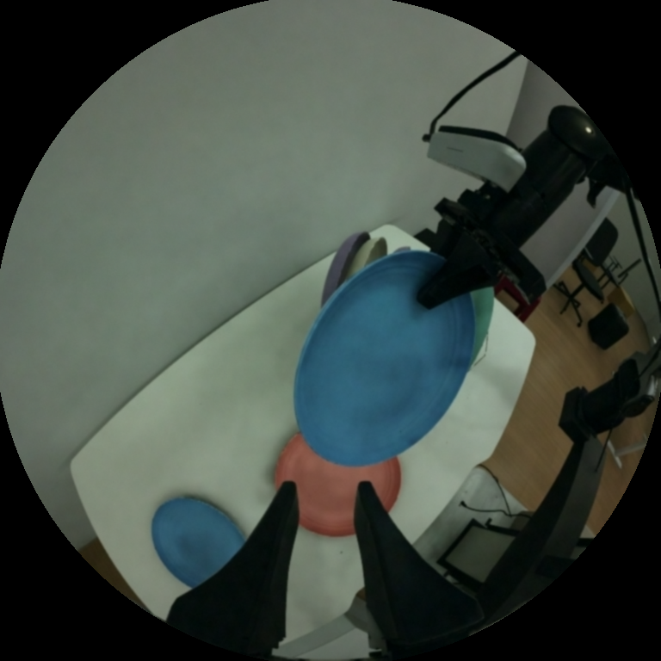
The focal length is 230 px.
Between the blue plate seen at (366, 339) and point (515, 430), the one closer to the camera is the blue plate seen at (366, 339).
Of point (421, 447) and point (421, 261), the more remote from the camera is point (421, 447).
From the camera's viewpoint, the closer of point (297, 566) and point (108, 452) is point (297, 566).
